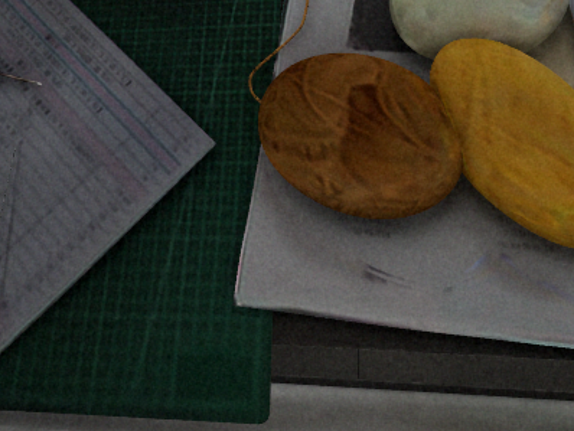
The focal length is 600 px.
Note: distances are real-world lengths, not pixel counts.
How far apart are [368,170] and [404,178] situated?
20mm

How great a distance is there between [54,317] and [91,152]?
108mm

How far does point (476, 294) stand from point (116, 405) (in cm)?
21.9

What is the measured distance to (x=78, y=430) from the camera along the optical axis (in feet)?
1.255

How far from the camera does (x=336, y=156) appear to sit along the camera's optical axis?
33.4 centimetres

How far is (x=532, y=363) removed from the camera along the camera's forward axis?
104.7cm

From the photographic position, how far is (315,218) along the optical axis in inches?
14.77

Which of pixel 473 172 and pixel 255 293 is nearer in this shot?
pixel 473 172

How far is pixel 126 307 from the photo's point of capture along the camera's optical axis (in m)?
0.378

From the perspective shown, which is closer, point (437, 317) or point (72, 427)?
point (437, 317)

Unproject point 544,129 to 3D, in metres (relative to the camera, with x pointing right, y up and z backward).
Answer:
(0.136, 0.047, -0.323)

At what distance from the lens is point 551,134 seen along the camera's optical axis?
1.058ft

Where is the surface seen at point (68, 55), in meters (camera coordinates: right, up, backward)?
(-0.157, 0.115, -0.416)

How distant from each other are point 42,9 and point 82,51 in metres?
0.052

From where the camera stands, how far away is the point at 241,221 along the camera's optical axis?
38.2 cm

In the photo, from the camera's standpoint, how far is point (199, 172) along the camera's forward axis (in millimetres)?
392

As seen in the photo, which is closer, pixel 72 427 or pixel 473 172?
pixel 473 172

